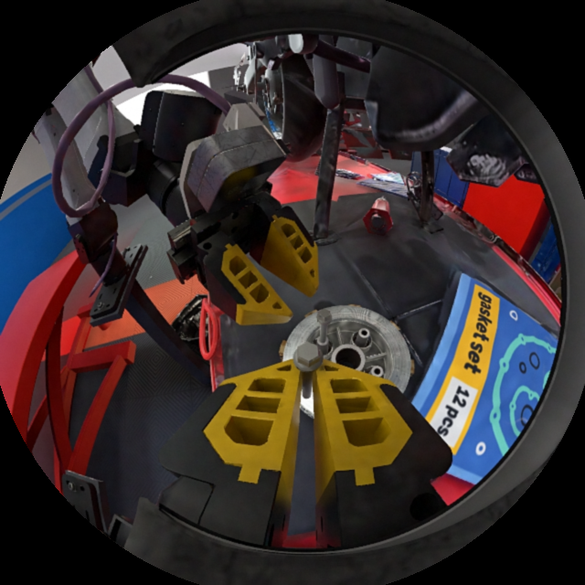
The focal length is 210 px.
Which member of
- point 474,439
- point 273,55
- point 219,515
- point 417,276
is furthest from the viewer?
point 417,276

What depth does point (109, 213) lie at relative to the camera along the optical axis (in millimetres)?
237

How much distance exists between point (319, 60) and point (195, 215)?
0.725 ft

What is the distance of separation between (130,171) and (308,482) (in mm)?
313

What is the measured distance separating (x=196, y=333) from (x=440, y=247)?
0.882m

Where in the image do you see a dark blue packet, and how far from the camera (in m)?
[369,183], 0.530 m

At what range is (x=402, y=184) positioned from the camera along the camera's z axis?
0.523 m

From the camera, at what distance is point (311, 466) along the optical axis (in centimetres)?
12.8

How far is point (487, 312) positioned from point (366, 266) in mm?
187

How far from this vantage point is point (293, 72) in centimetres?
28.8

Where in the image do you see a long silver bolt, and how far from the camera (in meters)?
(305, 352), 0.073 meters

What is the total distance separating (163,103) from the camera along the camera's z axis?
0.311ft

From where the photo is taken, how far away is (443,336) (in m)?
0.185

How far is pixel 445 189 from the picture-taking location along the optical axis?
3.083 ft

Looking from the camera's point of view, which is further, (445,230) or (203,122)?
(445,230)

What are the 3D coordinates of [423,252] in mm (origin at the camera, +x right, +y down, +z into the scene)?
(215, -65, 297)

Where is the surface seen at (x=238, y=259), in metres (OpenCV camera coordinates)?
(-0.035, -0.022, 0.133)

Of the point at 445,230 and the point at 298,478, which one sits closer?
the point at 298,478

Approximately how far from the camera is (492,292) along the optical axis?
21.3 cm
